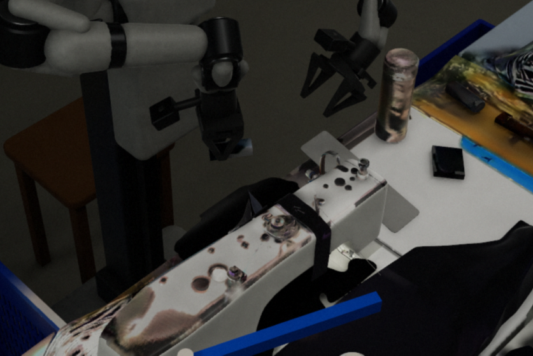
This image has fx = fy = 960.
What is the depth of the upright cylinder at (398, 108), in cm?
186.0
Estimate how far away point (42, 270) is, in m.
2.692
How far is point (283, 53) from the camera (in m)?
3.375
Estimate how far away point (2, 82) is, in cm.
327.9
